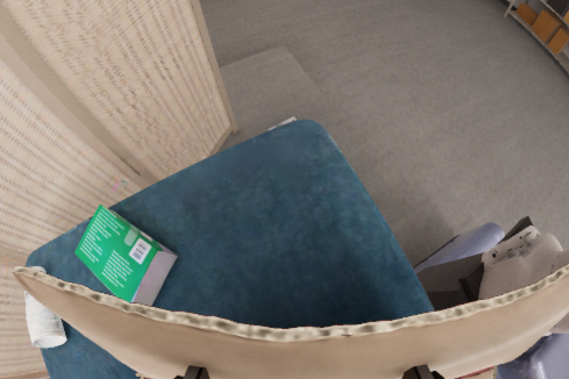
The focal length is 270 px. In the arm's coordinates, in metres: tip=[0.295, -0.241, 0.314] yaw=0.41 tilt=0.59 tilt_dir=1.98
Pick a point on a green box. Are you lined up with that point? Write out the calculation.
Green box: pixel (127, 249)
Going straight down, the gripper lands at: (299, 317)
Error right in the picture ~ -0.249 m
Error up in the picture ~ 0.080 m
Picture right, in the arm's axes = (cos(yaw), sin(yaw)) = (cos(0.41), sin(0.41)) = (0.917, 0.399)
Picture up, in the arm's axes = (-sin(yaw), cos(yaw)) = (-0.399, 0.917)
Move = error right * picture right + error up * picture up = -0.249 * (0.917, 0.399) + 0.080 * (-0.399, 0.917) = (-0.260, -0.026) m
New position = tip + move = (0.295, -0.241) + (-0.260, -0.026) = (0.035, -0.267) m
Length of the move = sqrt((-0.260)**2 + (-0.026)**2) = 0.261 m
Lined up (within 0.02 m)? 0.261 >= 0.02, so no
